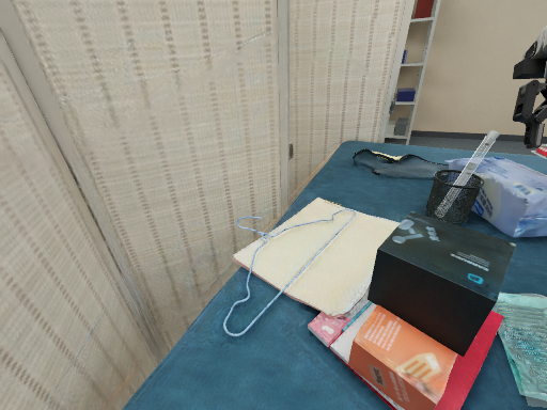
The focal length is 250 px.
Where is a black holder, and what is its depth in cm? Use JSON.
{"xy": [448, 199], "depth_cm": 53.1}
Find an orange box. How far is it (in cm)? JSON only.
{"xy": [428, 364], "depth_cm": 25.1}
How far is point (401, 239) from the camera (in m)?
0.29
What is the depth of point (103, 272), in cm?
57.6
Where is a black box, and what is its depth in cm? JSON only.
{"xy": [447, 276], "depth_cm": 23.9}
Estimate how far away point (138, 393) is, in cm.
30.2
